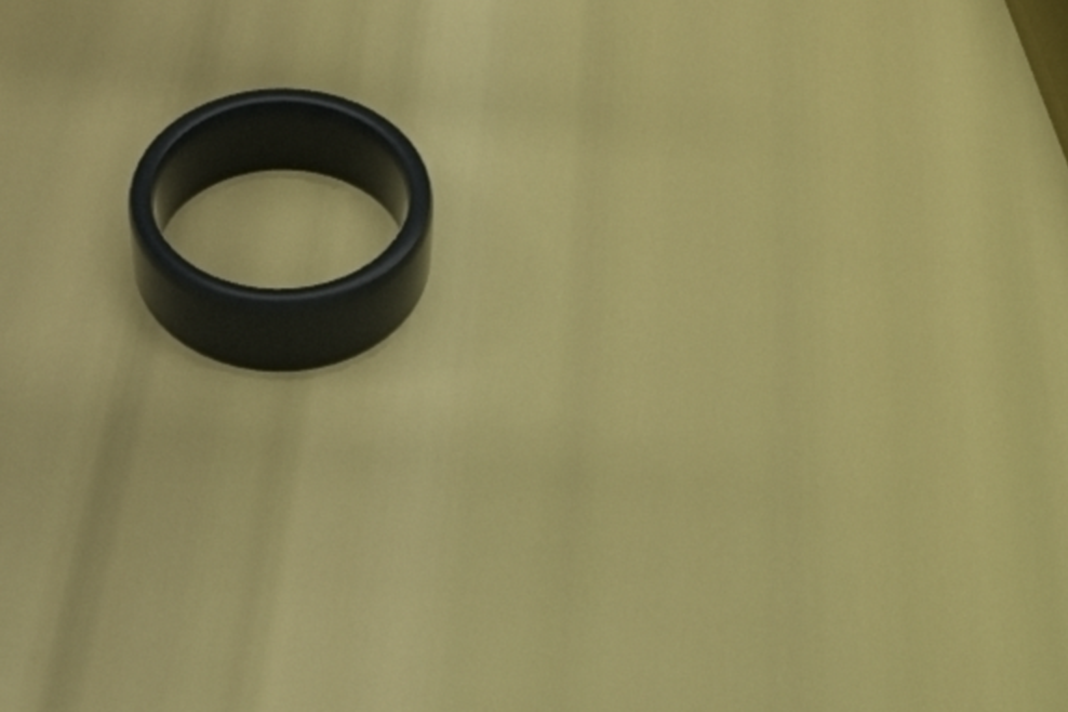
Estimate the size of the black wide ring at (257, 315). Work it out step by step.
True size ≈ 2.3 cm
Edge pixels: (128, 229), (433, 229)
Size in pixels = 433 - 128 = 305 px
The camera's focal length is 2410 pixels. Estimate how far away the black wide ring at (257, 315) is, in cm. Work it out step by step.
Distance = focal length * true size / size in pixels = 2410 * 2.3 / 305 = 18.2 cm
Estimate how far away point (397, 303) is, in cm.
17.9
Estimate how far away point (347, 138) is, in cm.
18.9
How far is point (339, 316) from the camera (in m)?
0.176
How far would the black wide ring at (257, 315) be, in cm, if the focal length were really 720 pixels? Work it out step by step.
Distance = focal length * true size / size in pixels = 720 * 2.3 / 305 = 5.4 cm
